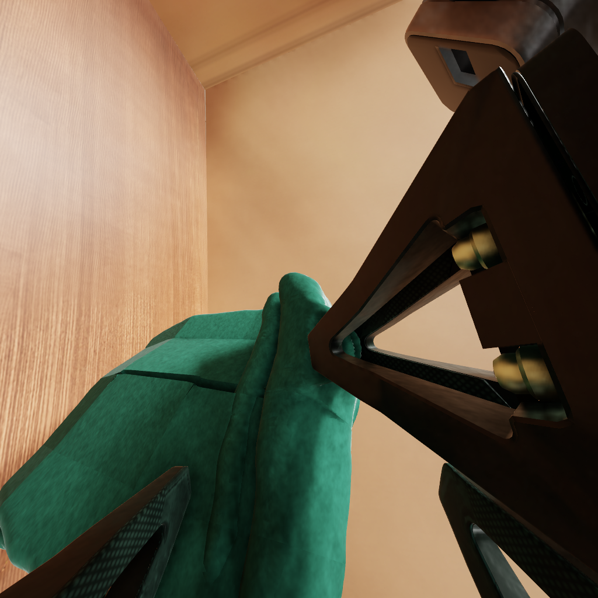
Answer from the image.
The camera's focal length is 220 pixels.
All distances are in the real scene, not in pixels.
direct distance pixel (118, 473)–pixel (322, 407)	0.099 metres.
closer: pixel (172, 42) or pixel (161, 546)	Pixel (161, 546).
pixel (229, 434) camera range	0.099 metres.
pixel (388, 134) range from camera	0.445 metres.
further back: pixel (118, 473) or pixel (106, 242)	Pixel (106, 242).
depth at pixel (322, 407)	0.094 metres.
